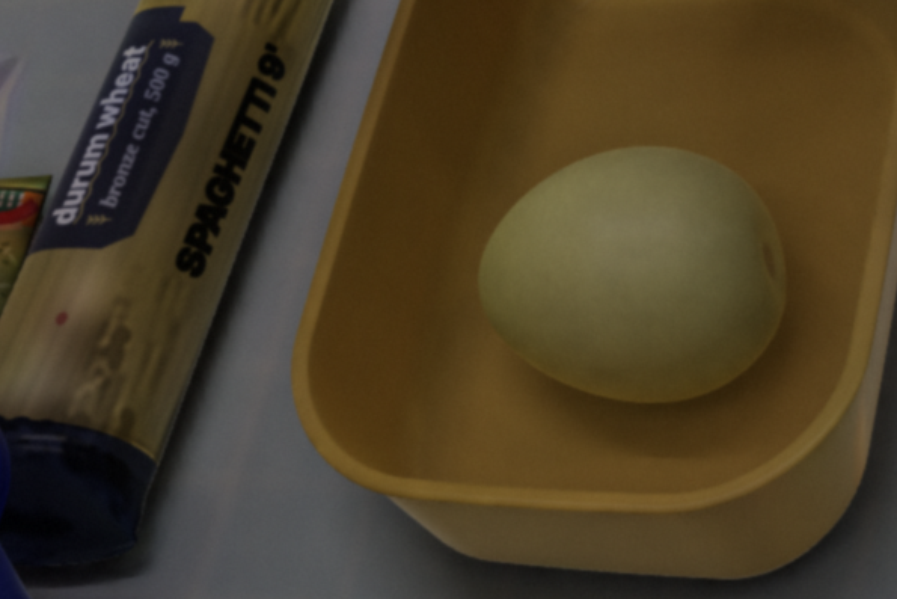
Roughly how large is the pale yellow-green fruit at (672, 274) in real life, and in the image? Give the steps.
Physical span ~ 8.5 cm
Opposite edges: (478, 274), (785, 274)
Span in the image = 785 - 478 = 307 px
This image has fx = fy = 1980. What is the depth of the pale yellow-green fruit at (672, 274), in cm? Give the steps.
Depth = focal length * physical span / span in the image = 1980 * 8.5 / 307 = 54.8 cm
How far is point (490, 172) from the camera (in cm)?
63.6
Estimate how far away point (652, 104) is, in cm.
63.7
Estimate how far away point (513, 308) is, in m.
0.546
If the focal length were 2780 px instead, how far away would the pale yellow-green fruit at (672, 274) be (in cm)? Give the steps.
Depth = focal length * physical span / span in the image = 2780 * 8.5 / 307 = 77.0 cm
